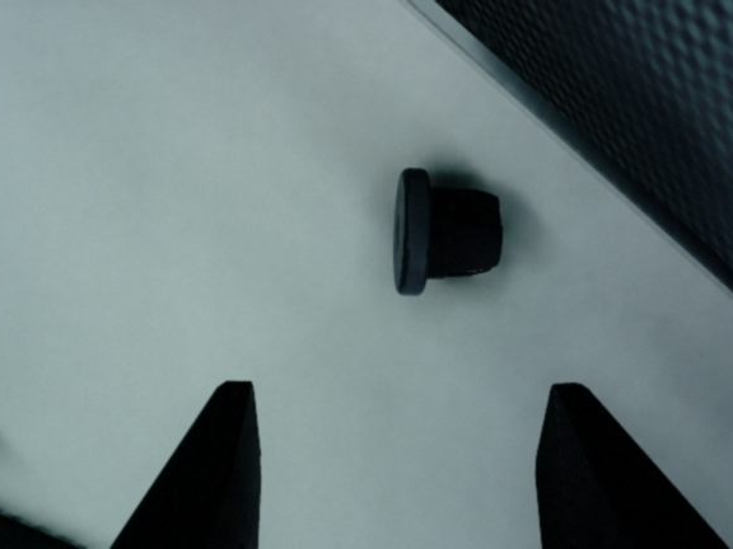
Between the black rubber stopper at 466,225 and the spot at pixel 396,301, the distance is 2.5 centimeters.
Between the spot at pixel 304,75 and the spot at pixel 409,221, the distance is 3.4 centimeters.
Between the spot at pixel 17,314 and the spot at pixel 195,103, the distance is 5.5 centimeters.
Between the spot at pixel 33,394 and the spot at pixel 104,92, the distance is 6.0 centimeters.
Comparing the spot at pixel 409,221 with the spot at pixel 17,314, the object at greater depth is the spot at pixel 17,314.
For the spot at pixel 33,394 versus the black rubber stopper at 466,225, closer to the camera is the black rubber stopper at 466,225.
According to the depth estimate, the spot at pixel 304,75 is 14.3 centimeters from the camera.
